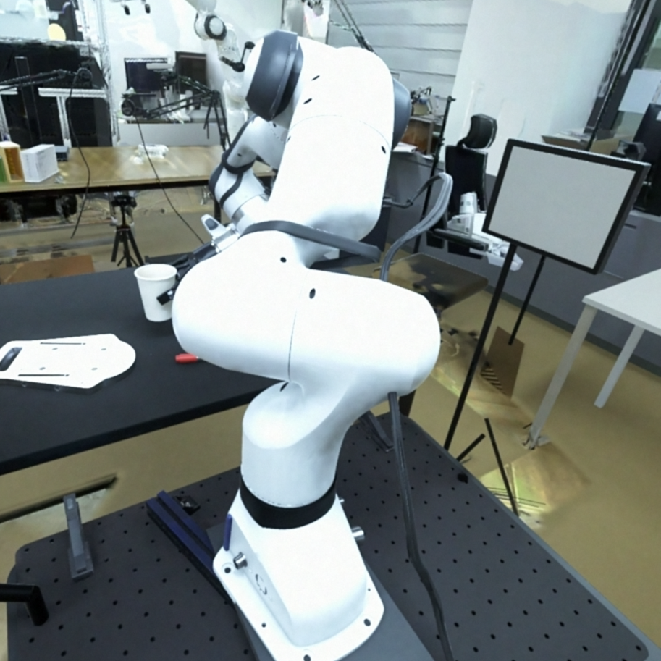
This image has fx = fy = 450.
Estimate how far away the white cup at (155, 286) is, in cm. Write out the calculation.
Physical size ≈ 13.0 cm
Endpoints: (155, 264), (155, 321)
Apparent size = 321 − 264 = 57 px
Distance from the camera = focal length × physical size / apparent size = 450 × 13.0 / 57 = 102.6 cm
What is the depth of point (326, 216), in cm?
41.9
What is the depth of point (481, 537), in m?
0.66
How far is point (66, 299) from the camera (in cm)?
120.0
